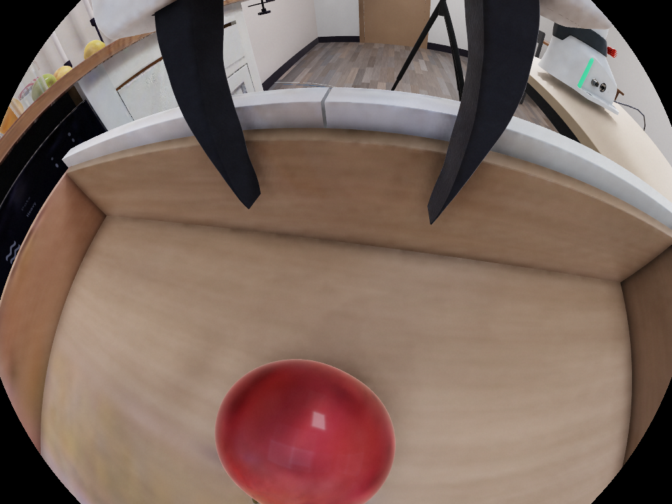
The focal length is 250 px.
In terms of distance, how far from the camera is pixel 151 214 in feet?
0.68

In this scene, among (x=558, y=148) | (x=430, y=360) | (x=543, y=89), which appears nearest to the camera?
(x=558, y=148)

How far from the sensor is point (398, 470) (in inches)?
4.07

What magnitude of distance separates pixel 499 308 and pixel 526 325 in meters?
0.03

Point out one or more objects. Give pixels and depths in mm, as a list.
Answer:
- red apple (273, 457): 54 mm

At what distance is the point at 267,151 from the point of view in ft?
0.39

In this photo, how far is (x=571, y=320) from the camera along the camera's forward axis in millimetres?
134

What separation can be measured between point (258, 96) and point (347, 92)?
1.92 inches

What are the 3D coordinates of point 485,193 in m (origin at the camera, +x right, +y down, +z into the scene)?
(0.080, -0.031, 0.112)

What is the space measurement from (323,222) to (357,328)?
0.07m

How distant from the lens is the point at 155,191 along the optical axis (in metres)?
0.17

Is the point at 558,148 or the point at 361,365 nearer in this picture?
the point at 558,148

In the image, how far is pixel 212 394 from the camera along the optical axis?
13.3 cm

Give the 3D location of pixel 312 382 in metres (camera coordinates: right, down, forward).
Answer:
(-0.008, 0.045, 0.077)

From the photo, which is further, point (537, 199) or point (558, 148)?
point (537, 199)

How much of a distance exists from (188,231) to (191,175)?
0.08m

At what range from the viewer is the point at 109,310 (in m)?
0.17

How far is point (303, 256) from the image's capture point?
182 mm
